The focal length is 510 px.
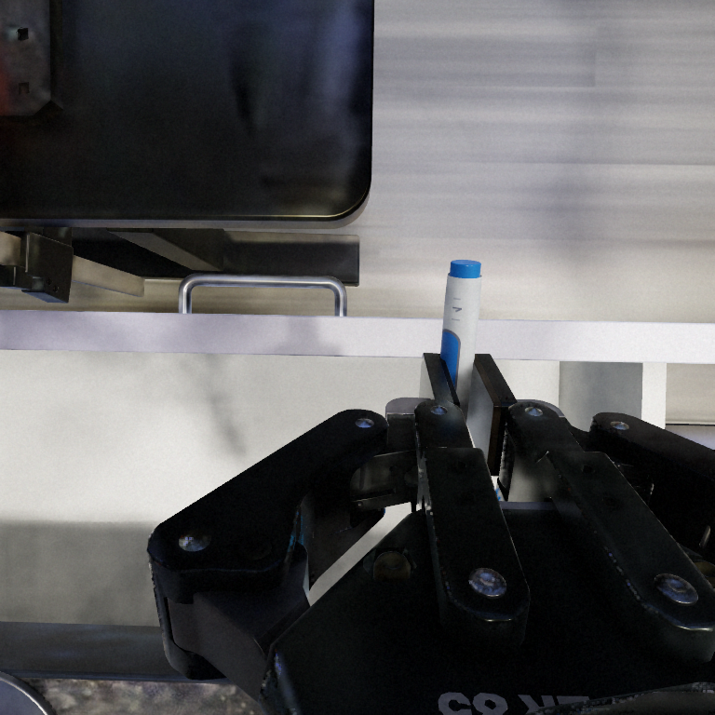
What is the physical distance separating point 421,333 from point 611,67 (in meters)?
1.069

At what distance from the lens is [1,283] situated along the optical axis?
288 millimetres

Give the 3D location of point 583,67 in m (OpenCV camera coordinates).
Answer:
(0.447, -0.575, 1.018)

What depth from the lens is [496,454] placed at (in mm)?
136

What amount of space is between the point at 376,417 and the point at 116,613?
14.67 inches

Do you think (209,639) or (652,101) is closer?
(209,639)

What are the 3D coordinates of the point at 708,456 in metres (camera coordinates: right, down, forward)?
(0.072, 0.020, 0.106)

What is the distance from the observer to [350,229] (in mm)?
1031

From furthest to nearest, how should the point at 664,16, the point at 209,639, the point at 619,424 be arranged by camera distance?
the point at 664,16, the point at 619,424, the point at 209,639

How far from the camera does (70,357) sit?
1.271ft

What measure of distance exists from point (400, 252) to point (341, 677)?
3.283ft

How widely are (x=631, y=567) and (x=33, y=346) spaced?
0.851 feet

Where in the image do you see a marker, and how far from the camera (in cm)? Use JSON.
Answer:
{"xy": [460, 354], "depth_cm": 15.4}

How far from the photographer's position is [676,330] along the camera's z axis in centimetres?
23.9

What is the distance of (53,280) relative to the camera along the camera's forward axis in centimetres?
32.1

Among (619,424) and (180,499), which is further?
(180,499)

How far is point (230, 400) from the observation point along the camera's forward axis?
1.266 feet

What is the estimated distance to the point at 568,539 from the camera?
8.8 centimetres
